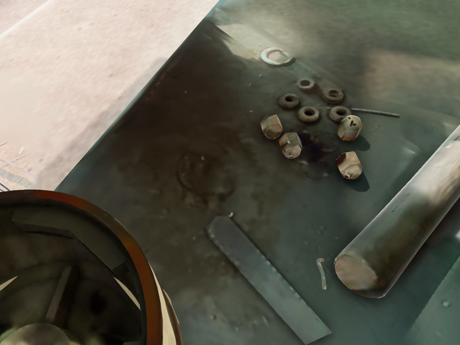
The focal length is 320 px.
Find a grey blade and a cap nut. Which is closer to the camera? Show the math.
Grey blade: pixel (245, 247), depth ≈ 24.8 cm
Cap nut: pixel (289, 149), depth ≈ 28.3 cm
Comparison: 24.8 < 28.3
Closer to the camera: grey blade
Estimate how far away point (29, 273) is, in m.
0.178
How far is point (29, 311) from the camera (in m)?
0.170
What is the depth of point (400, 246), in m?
0.205
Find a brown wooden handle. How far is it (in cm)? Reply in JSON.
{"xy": [364, 265], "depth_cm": 19.8}
